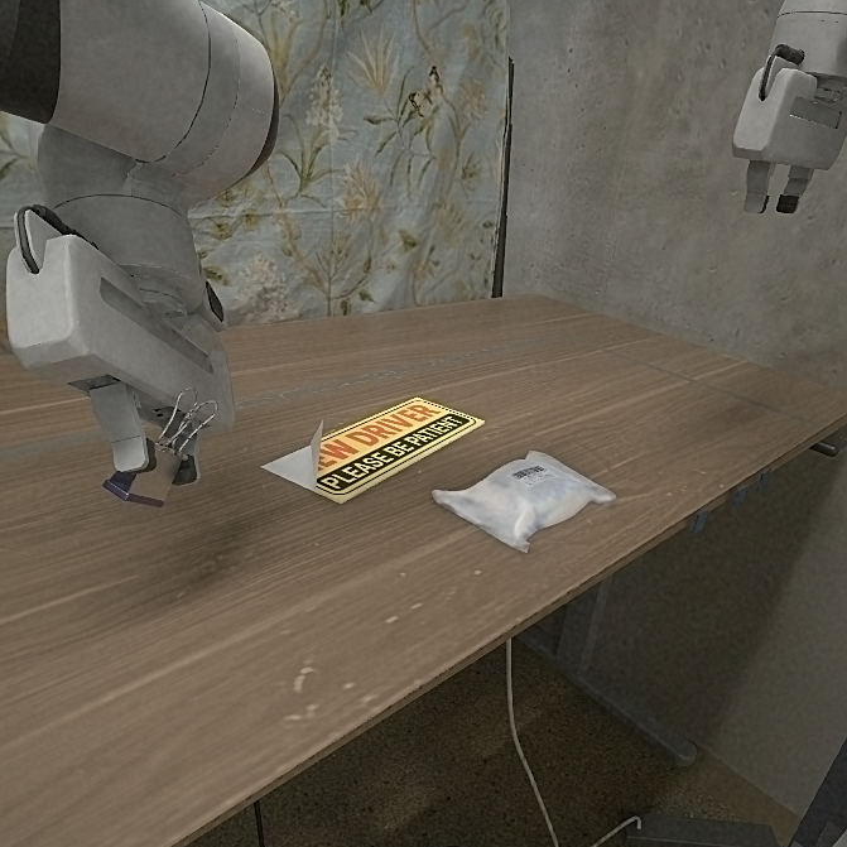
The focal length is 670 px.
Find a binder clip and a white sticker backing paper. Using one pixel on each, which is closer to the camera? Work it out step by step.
Binder clip: pixel (139, 490), depth ≈ 40.8 cm
White sticker backing paper: pixel (297, 461), depth ≈ 68.4 cm
Comparison: 40.8 < 68.4
Closer: binder clip
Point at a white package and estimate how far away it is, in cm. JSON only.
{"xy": [523, 486], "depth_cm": 63.4}
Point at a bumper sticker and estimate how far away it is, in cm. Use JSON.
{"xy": [345, 467], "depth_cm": 68.0}
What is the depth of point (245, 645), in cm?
45.1
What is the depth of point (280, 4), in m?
0.893
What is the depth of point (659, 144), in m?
1.280
